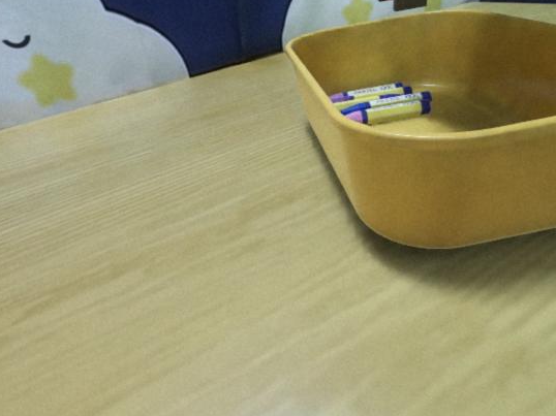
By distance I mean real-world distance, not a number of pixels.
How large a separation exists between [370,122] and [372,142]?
0.518 feet

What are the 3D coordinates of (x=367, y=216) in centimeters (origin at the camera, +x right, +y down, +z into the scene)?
(4.4, 0.4, 18.4)

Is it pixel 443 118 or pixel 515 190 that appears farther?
pixel 443 118

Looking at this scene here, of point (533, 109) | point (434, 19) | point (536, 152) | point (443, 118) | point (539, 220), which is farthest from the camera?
point (434, 19)

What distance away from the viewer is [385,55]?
1.108 ft

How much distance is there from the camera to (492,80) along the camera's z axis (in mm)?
285

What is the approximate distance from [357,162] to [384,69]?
0.711 ft

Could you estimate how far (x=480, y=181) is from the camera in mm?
143

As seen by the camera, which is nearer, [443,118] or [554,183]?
[554,183]

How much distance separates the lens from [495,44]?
0.278 meters

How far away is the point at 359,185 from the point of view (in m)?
0.176

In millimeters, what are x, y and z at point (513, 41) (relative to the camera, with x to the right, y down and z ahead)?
(167, -118, 260)

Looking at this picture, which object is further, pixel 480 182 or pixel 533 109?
pixel 533 109

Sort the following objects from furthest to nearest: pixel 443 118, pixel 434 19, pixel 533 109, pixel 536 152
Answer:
1. pixel 434 19
2. pixel 443 118
3. pixel 533 109
4. pixel 536 152

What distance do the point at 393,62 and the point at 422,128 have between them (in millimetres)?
97

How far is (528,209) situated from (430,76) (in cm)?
22.5

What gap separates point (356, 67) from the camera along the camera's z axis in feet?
1.117

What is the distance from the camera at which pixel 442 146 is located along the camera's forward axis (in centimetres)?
13.1

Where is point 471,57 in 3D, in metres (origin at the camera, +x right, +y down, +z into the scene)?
(0.162, -0.126, 0.308)

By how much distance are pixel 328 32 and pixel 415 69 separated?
0.294 feet

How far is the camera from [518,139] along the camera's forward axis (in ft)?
0.423

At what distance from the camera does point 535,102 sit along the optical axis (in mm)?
245

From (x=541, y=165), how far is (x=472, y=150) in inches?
1.28
